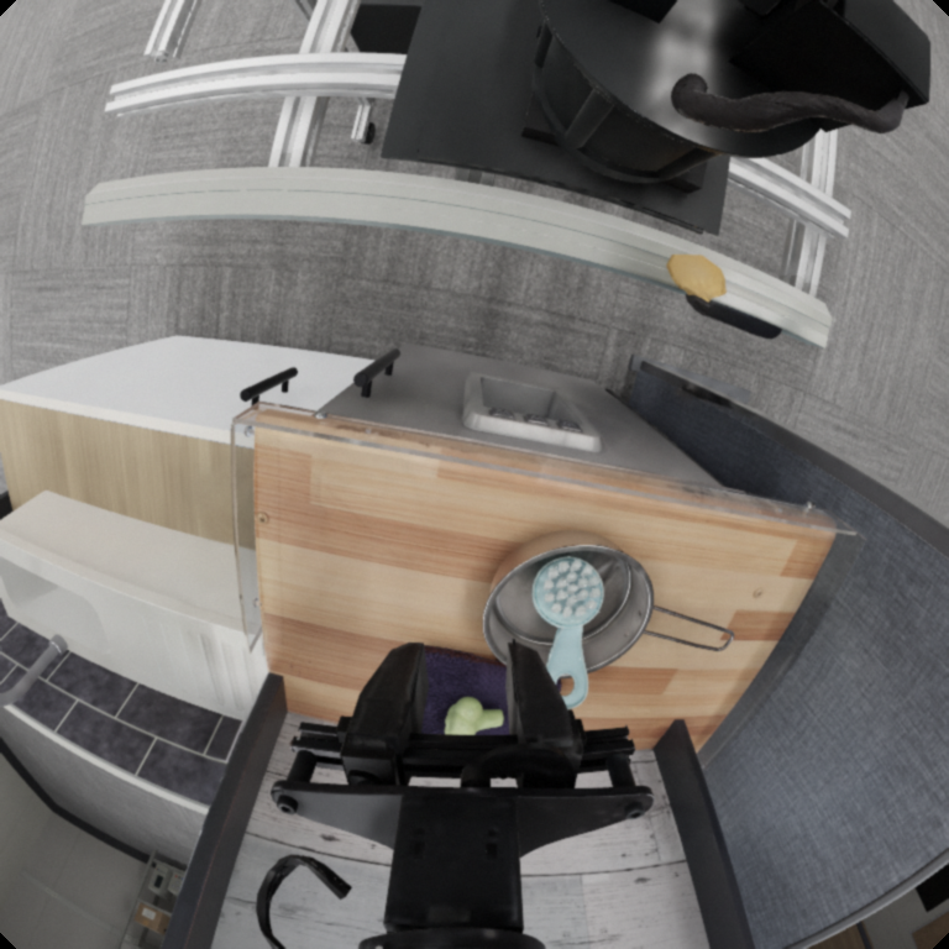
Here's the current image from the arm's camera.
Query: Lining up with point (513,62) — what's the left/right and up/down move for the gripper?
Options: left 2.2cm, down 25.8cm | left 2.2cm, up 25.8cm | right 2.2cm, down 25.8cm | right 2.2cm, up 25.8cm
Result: right 2.2cm, up 25.8cm
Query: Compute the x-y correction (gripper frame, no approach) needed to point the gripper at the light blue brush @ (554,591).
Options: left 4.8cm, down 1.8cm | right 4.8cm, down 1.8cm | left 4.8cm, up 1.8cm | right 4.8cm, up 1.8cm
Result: right 4.8cm, down 1.8cm
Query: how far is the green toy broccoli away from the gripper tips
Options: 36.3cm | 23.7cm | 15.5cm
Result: 15.5cm
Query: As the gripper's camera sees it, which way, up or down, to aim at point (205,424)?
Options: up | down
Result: up
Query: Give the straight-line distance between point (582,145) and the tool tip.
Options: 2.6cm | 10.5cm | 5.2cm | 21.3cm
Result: 21.3cm
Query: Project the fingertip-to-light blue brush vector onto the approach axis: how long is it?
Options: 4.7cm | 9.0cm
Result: 9.0cm
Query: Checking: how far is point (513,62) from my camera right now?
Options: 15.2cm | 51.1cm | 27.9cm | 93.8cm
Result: 15.2cm
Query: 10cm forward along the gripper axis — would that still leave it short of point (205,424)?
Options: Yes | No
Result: Yes
